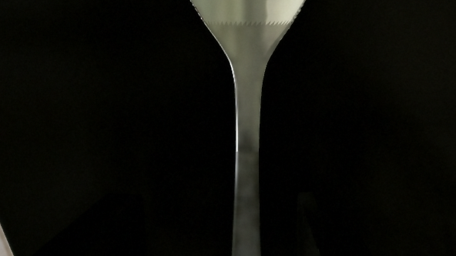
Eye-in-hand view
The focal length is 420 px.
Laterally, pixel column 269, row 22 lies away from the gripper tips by 0.01 meters right.
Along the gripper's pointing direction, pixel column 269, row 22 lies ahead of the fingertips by 0.01 meters.
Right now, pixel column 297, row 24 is 0.05 meters from the gripper tips.
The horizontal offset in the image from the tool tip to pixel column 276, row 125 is 0.01 meters right.
